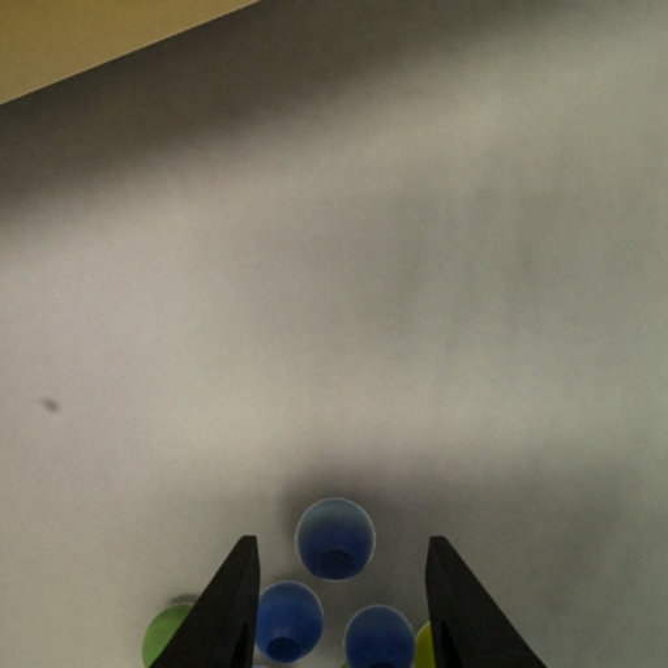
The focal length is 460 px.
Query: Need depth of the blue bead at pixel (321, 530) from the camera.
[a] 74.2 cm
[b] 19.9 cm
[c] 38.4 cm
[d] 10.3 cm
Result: [d]
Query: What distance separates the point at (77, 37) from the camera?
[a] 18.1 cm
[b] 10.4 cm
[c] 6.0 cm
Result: [c]
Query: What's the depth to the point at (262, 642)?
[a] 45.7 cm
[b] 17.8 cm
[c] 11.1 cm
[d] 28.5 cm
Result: [c]
